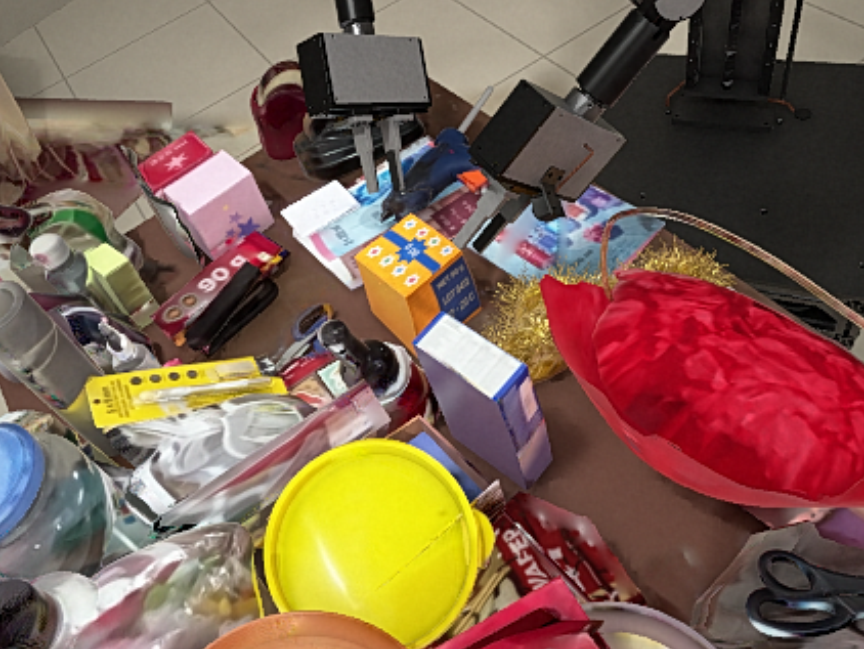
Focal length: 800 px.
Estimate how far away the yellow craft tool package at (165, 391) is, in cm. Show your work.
True span ≈ 19.2 cm
Endpoints: (90, 403), (266, 376)
Span in the image = √((266 − 90)² + (403 − 376)²) = 178 px
Depth = focal length × true span / span in the image = 800 × 19.2 / 178 = 86.3 cm
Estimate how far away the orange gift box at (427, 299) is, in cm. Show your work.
True span ≈ 12.1 cm
Endpoints: (376, 315), (474, 286)
Span in the image = √((474 − 376)² + (315 − 286)²) = 102 px
Depth = focal length × true span / span in the image = 800 × 12.1 / 102 = 94.9 cm
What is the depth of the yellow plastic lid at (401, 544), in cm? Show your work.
True span ≈ 17.7 cm
Endpoints: (274, 506), (476, 568)
Span in the image = √((476 − 274)² + (568 − 506)²) = 211 px
Depth = focal length × true span / span in the image = 800 × 17.7 / 211 = 67.1 cm
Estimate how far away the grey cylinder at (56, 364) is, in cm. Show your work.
True span ≈ 6.3 cm
Endpoints: (32, 391), (75, 344)
Span in the image = √((75 − 32)² + (391 − 344)²) = 64 px
Depth = focal length × true span / span in the image = 800 × 6.3 / 64 = 78.8 cm
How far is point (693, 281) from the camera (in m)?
0.78
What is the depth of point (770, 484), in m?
0.65
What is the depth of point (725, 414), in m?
0.68
